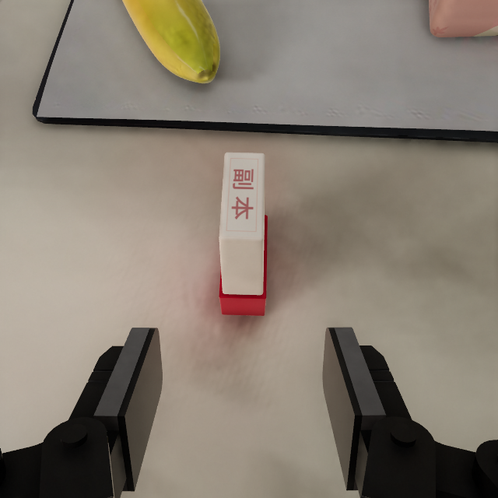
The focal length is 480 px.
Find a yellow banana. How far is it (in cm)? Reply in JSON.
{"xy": [188, 48], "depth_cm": 22.8}
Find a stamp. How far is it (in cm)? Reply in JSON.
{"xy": [250, 236], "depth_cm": 14.5}
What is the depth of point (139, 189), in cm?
22.9
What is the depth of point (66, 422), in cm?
9.9
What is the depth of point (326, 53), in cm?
26.1
